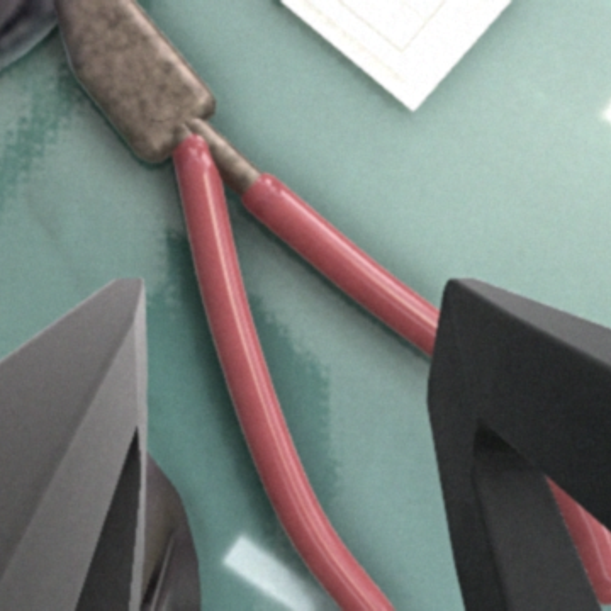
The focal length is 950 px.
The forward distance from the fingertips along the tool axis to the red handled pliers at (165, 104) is 10.1 centimetres.
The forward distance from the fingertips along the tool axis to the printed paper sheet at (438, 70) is 11.3 centimetres.
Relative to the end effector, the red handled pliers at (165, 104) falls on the left.
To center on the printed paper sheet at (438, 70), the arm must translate right.
